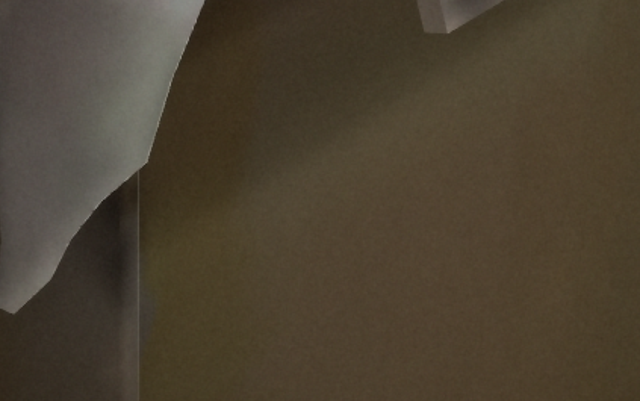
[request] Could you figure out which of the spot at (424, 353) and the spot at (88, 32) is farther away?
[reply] The spot at (424, 353)
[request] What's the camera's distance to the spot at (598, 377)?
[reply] 72.5 cm
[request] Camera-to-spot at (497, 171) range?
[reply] 67.4 cm
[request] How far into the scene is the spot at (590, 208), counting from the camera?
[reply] 70.2 cm
